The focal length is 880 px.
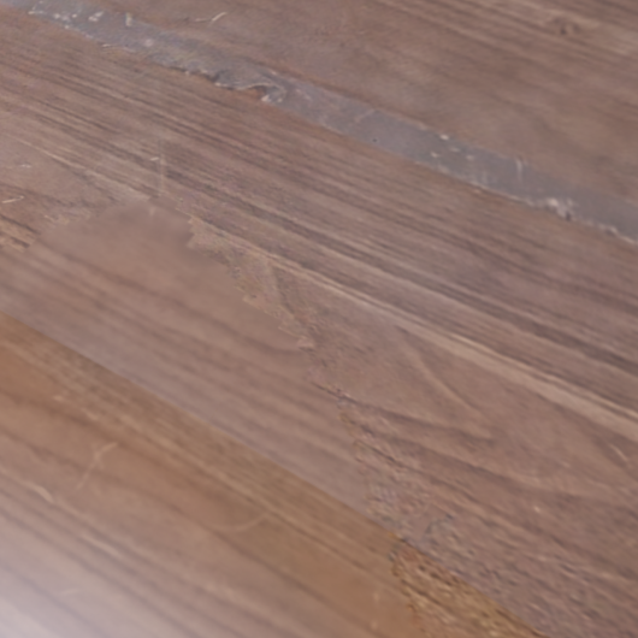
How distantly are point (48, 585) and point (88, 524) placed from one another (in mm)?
22

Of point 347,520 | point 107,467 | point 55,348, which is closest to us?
point 347,520

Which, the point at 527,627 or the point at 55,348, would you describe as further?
the point at 55,348

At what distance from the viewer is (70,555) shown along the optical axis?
0.29 metres

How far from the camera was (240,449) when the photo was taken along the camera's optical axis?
0.30m

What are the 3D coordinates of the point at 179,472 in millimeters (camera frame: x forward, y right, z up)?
(296, -47, -51)

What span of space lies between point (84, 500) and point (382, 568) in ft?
0.33

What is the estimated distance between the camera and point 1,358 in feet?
1.08

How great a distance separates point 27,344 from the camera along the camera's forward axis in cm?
33.1

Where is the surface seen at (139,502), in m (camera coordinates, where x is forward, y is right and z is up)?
(0.292, -0.059, -0.061)

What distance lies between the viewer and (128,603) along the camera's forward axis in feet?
0.90

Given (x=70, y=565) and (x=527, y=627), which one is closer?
(x=527, y=627)

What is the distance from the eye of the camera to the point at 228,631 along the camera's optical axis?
0.27m

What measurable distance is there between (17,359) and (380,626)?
165 mm

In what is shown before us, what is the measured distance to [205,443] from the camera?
0.30 metres

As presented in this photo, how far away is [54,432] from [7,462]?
1.8 centimetres

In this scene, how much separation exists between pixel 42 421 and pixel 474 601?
0.16 m

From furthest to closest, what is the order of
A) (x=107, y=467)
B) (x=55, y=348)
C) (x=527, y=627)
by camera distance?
1. (x=55, y=348)
2. (x=107, y=467)
3. (x=527, y=627)

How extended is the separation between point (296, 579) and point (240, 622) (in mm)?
21

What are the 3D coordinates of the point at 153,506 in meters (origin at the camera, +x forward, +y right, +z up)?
(0.291, -0.054, -0.062)

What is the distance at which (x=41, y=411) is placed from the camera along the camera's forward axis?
1.033ft

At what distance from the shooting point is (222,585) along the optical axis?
0.900 feet

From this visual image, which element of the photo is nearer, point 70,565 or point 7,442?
point 70,565
